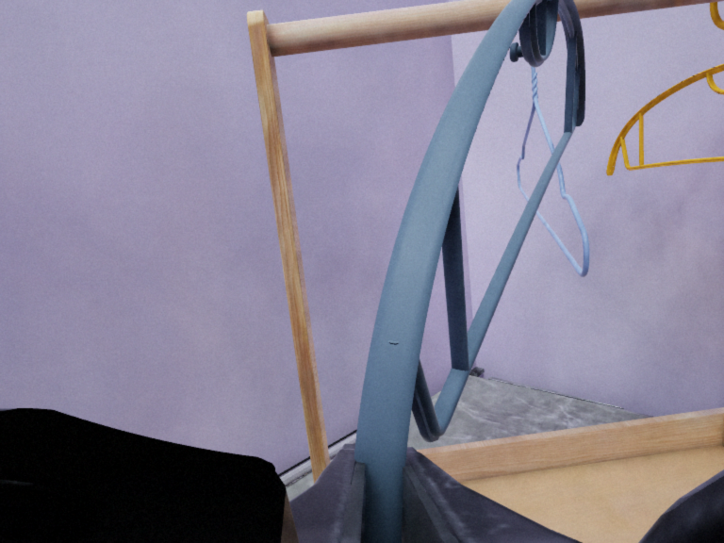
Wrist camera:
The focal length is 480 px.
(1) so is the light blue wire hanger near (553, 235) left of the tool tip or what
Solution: No
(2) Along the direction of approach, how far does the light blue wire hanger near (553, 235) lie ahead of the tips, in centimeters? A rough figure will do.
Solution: 29 centimeters
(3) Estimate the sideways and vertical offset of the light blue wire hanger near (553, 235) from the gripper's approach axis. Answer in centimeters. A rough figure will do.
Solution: 16 centimeters right, then 9 centimeters down
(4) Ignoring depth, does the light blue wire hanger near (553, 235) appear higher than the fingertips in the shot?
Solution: Yes
